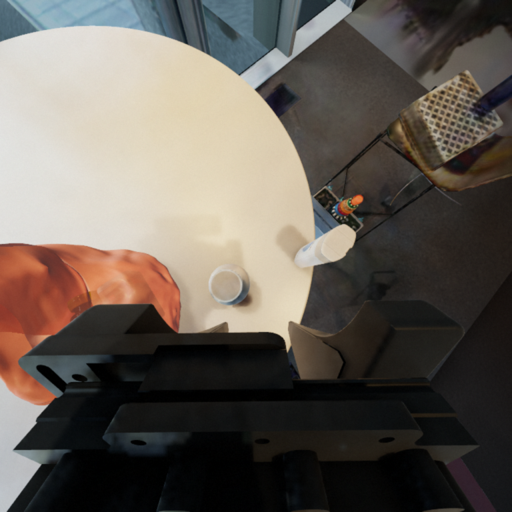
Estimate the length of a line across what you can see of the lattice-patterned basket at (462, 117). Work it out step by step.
True size ≈ 29.2 cm
Opposite edges: (429, 92), (466, 150)
Apparent size = √((466 - 429)² + (150 - 92)²) = 69 px
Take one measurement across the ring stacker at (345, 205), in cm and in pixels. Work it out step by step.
True size ≈ 18.5 cm
Opposite edges: (334, 217), (357, 194)
Apparent size = √((357 - 334)² + (217 - 194)²) = 33 px
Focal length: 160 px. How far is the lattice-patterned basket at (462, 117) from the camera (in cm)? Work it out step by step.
Distance = focal length · true size / apparent size = 160 · 29.2 / 69 = 67.7 cm
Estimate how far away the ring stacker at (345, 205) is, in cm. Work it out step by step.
Distance = focal length · true size / apparent size = 160 · 18.5 / 33 = 89.7 cm
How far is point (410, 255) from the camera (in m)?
1.41
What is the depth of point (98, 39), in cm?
33.9
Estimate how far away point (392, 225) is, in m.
1.44
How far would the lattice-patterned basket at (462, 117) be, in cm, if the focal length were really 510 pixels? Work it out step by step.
Distance = focal length · true size / apparent size = 510 · 29.2 / 69 = 215.8 cm
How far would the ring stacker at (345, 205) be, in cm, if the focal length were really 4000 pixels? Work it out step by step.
Distance = focal length · true size / apparent size = 4000 · 18.5 / 33 = 2242.4 cm
